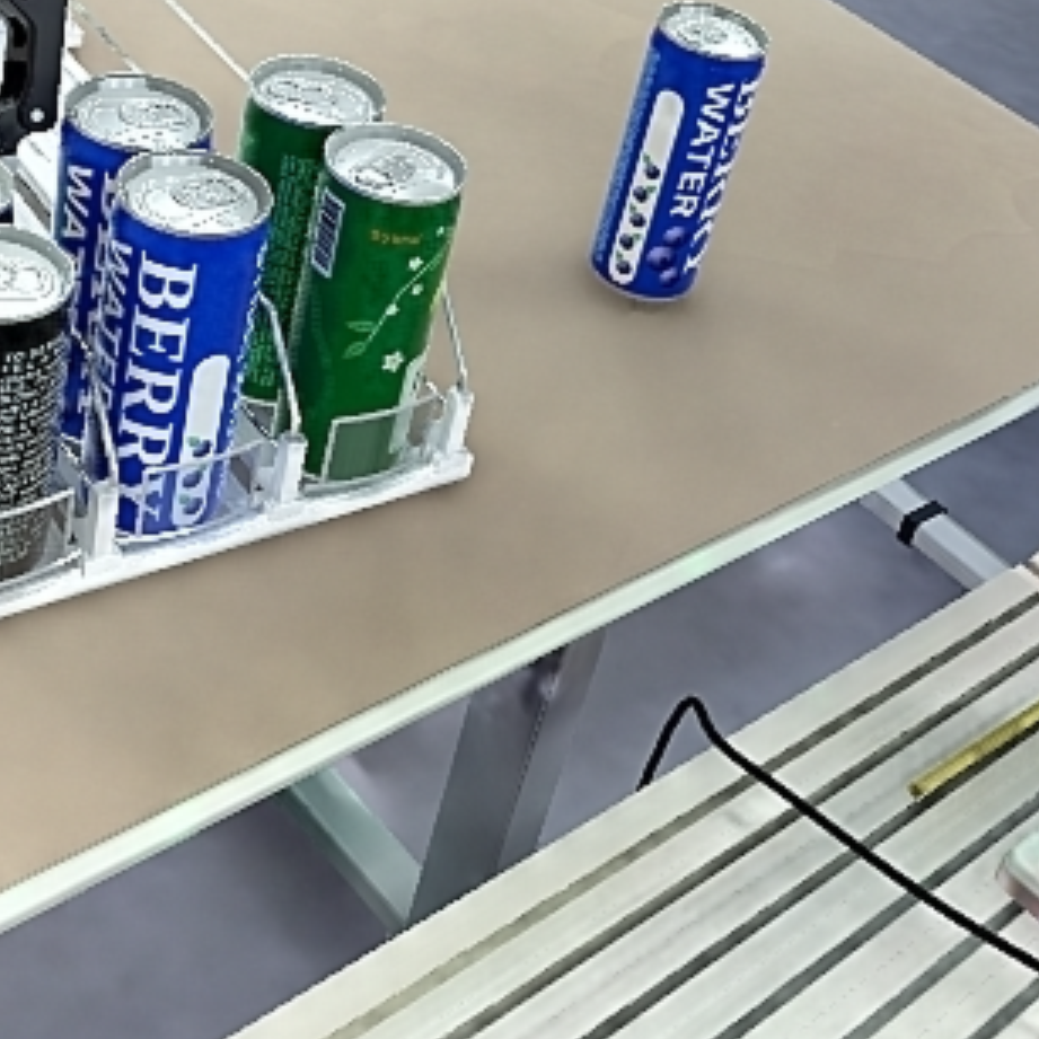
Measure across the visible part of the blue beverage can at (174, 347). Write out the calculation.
Actual size ≈ 10.9 cm
Edge pixels: (160, 466), (198, 149)
Size in the image = √((198 − 160)² + (466 − 149)²) = 319 px
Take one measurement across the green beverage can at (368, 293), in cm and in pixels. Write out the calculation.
Actual size ≈ 10.9 cm
Edge pixels: (344, 416), (402, 125)
Size in the image = √((402 − 344)² + (416 − 125)²) = 297 px
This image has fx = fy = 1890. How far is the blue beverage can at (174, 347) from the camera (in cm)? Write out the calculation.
Depth = focal length × actual size ÷ size in the image = 1890 × 10.9 ÷ 319 = 64.6 cm
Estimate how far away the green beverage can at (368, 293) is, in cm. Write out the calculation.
Depth = focal length × actual size ÷ size in the image = 1890 × 10.9 ÷ 297 = 69.4 cm
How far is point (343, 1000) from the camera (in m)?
0.704
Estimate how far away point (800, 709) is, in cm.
88.4
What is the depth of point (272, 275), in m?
0.710
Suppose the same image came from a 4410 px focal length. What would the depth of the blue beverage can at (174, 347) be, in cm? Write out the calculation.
Depth = focal length × actual size ÷ size in the image = 4410 × 10.9 ÷ 319 = 150.7 cm
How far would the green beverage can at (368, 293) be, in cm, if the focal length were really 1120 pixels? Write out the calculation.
Depth = focal length × actual size ÷ size in the image = 1120 × 10.9 ÷ 297 = 41.1 cm
